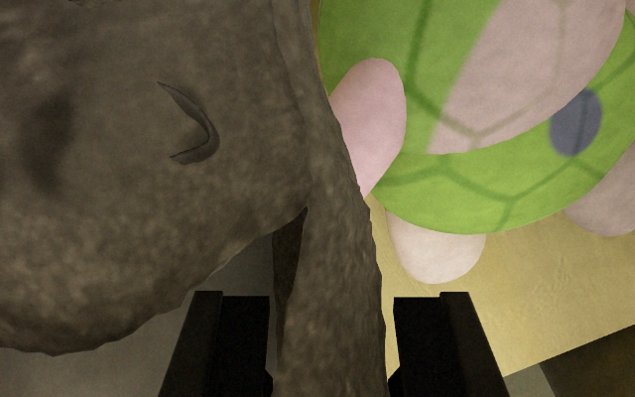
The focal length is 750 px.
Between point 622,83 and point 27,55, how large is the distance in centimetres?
30.4

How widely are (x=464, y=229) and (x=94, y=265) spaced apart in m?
0.28

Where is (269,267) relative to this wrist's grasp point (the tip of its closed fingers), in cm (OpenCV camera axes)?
(-1.2, -1.2, 2.2)

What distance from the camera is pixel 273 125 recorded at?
4.36 inches

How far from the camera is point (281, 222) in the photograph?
0.11 meters

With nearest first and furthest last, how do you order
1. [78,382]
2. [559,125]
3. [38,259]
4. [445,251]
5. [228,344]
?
[38,259] → [228,344] → [78,382] → [559,125] → [445,251]

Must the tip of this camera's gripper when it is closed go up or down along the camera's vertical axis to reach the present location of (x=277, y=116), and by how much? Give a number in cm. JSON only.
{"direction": "up", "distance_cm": 3.8}

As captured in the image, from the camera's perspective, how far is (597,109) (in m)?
0.34

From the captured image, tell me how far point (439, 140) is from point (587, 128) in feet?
0.24

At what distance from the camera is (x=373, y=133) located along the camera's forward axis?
311 mm

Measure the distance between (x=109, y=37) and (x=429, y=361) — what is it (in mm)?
63

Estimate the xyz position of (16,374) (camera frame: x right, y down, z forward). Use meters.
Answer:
(-0.056, 0.033, 0.141)

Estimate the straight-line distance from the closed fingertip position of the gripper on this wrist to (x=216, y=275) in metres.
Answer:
0.03

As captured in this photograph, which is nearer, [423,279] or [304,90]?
[304,90]

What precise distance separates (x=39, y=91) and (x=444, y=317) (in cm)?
6.7

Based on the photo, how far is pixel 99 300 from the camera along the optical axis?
0.09 m

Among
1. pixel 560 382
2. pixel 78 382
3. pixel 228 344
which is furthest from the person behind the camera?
pixel 560 382

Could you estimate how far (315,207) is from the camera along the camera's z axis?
114 mm

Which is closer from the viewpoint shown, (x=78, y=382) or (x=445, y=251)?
(x=78, y=382)

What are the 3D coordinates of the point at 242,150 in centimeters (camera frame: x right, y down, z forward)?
(-1.1, -0.7, 10.6)

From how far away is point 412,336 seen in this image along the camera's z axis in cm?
11.3

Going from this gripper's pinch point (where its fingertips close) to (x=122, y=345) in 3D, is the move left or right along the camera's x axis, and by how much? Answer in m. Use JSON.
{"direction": "left", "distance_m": 0.039}

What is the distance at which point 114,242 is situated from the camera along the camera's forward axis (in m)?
0.09

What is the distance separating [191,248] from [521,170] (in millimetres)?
256

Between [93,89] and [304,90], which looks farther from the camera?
[304,90]

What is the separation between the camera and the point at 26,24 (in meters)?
0.10

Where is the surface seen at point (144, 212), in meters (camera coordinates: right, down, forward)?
(-0.022, 0.002, 0.096)
